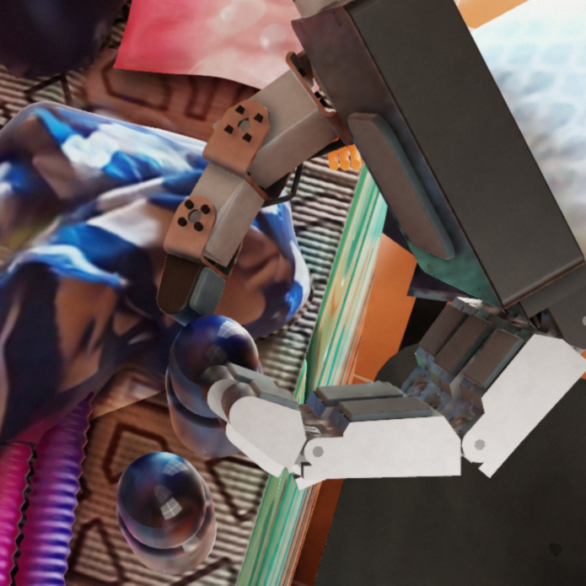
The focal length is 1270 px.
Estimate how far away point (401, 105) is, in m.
0.432
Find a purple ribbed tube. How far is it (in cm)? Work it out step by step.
Location: (45, 562)
Opposite edges: (31, 484), (77, 492)
Size in pixels = sqrt((77 - 31)^2 + (492 - 484)^2) = 47 px
Actual size: about 2.3 cm
Depth = focal length * actual size / size in pixels = 1270 * 2.3 / 47 = 62.1 cm
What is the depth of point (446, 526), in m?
1.327
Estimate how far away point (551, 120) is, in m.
1.213
